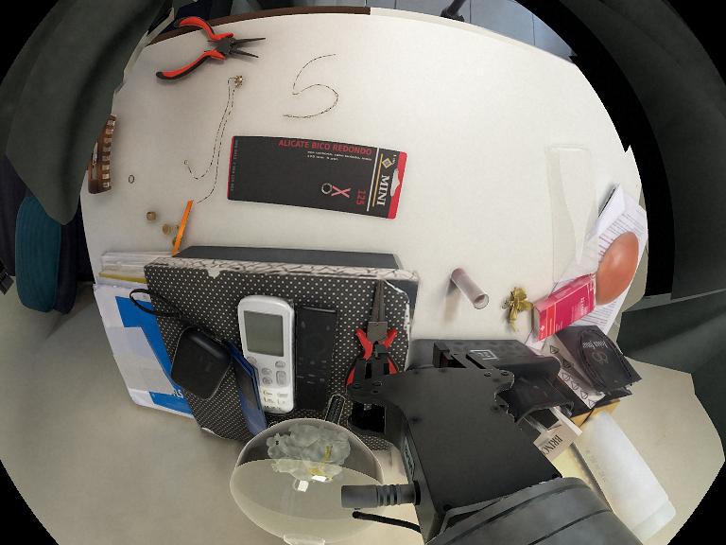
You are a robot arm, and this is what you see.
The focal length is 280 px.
- Which of the translucent rounded container near (300, 431) and the clear plastic packaging near (579, 196) is at the front, depth-wise?
- the translucent rounded container
- Is the white remote control near (269, 329) nearer the camera than the white bottle near (599, 431), or is it the reverse?
- the white remote control
- The point at (366, 341): less than 200 millimetres from camera?
- no
- Of the point at (561, 424) and the printed sheets near (607, 225), which one is farther from the camera?
- the printed sheets near (607, 225)
- Which of these two is further from the camera: the point at (481, 407), the point at (665, 207)?
- the point at (481, 407)
- Please tell me the depth of the point at (545, 35) as seen from the camera. Spell it out.
- eight hundred seventy-nine millimetres
- Give the depth of the point at (265, 251) relative to the camera. Spell it out.
- three hundred one millimetres
